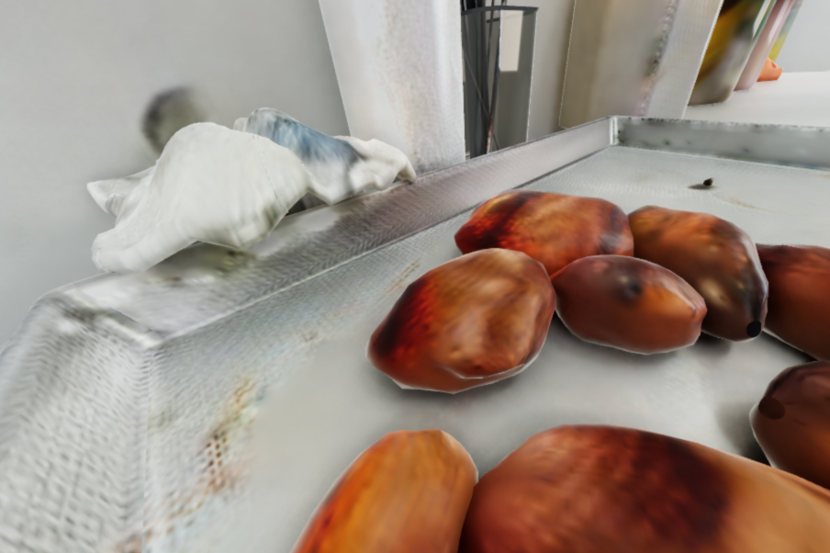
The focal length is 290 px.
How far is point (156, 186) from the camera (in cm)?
9.5
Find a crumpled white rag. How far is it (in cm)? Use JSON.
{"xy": [208, 200], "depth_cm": 9.4}
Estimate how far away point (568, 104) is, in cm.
34.3
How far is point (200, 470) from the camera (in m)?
0.070
